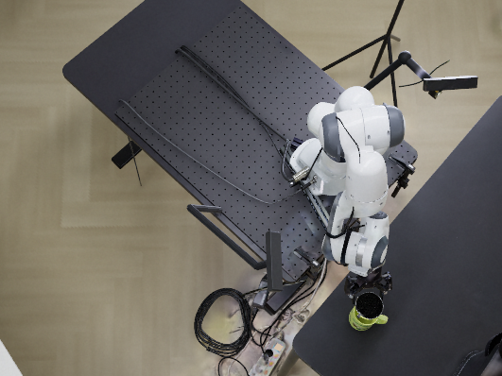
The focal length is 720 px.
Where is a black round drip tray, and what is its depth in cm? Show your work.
Pixel: (372, 305)
Edge pixels: (355, 305), (383, 305)
Span in pixels = 383 - 355 = 28 px
Physical span: about 9.0 cm
Depth = focal length * physical span / span in pixels = 720 * 9.0 / 28 = 231.4 cm
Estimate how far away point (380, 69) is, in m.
3.541
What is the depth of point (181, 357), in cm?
309.0
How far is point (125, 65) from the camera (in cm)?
262.6
